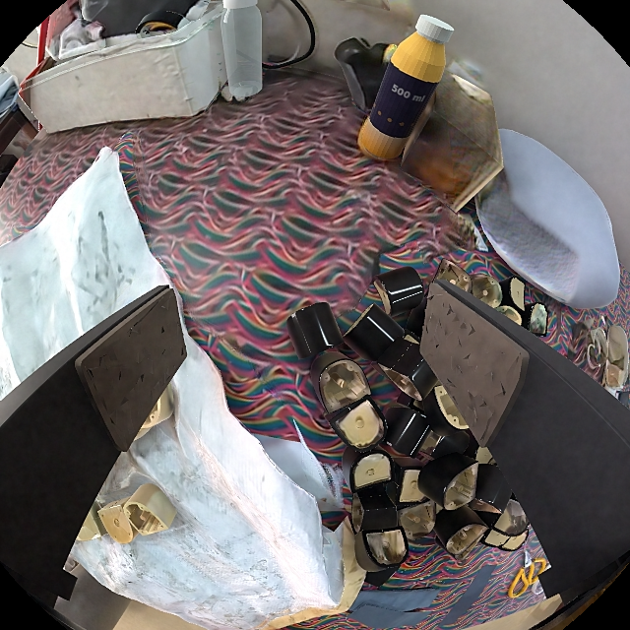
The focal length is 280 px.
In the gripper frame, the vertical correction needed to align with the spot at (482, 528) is ten inches down.
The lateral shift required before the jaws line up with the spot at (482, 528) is eight inches to the right.
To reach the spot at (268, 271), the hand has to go left.
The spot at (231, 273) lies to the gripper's left.
